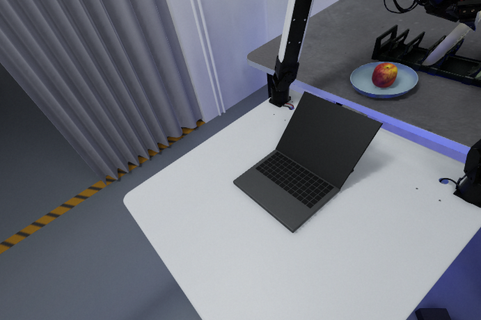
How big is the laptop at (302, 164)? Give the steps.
Actual size ≈ 32.0 cm
Edges: (266, 211), (348, 108)
Size in pixels = √((348 - 266)² + (211 - 108)²) = 132 px
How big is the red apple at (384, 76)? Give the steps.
Actual size ≈ 7.9 cm
Edges: (384, 62), (384, 87)
Size in pixels = 87 - 62 = 25 px
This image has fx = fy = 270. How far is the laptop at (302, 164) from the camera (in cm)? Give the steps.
Depth = focal length × actual size / size in pixels = 270 × 32.0 / 132 = 65.5 cm
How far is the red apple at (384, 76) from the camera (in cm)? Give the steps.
Depth = focal length × actual size / size in pixels = 270 × 7.9 / 25 = 85.3 cm
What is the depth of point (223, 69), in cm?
200.9
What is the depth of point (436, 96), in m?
0.816
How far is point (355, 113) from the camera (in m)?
0.635
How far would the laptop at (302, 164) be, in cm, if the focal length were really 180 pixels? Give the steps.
Depth = focal length × actual size / size in pixels = 180 × 32.0 / 132 = 43.6 cm
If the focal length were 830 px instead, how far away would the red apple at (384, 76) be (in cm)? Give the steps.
Depth = focal length × actual size / size in pixels = 830 × 7.9 / 25 = 262.3 cm
